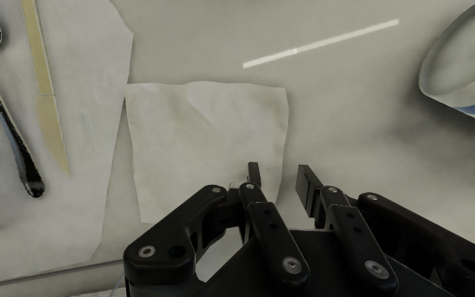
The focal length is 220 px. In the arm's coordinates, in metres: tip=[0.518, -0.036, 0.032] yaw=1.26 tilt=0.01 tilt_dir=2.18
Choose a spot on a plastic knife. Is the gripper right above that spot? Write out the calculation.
Plastic knife: at (46, 121)
Spot straight below the gripper: (272, 167)
Error right in the picture ≈ -0.180 m
Error up in the picture ≈ 0.029 m
Picture right, in the arm's axes = (cos(yaw), sin(yaw)) = (cos(1.26), sin(1.26)) = (0.306, 0.952)
Picture up, in the arm's axes = (-sin(yaw), cos(yaw)) = (-0.952, 0.306)
Move = error right × picture right + error up × picture up = -0.180 × (0.306, 0.952) + 0.029 × (-0.952, 0.306) = (-0.083, -0.162) m
Target = tip + move = (0.518, -0.036) + (-0.083, -0.162) = (0.435, -0.198) m
Distance to move = √((-0.083)² + (-0.162)²) = 0.182 m
Lined up (within 0.02 m)? 0.182 ≥ 0.02, so no
